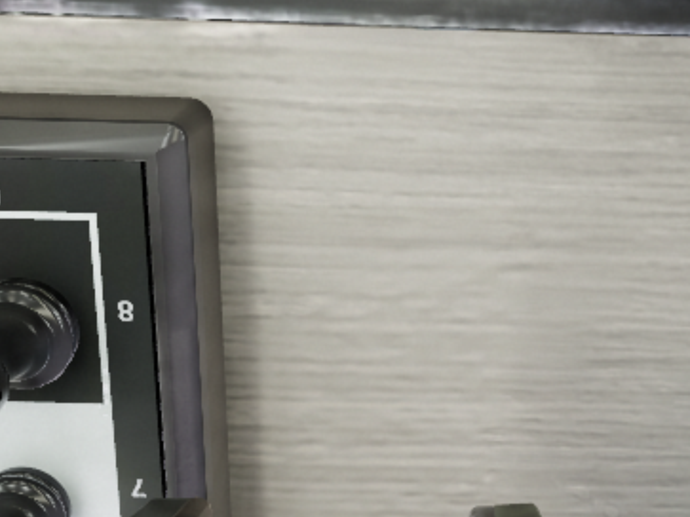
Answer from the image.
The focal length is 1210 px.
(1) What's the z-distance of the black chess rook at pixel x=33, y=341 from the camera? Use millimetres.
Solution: 192 mm
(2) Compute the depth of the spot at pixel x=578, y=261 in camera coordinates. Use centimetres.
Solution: 20.6 cm
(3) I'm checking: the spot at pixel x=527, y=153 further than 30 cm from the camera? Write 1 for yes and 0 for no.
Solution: 0
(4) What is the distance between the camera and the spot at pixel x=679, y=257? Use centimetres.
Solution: 20.3 cm
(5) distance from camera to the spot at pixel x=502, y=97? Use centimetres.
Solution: 19.8 cm
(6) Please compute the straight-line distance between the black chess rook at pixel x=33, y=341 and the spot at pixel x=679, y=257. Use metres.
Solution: 0.106 m
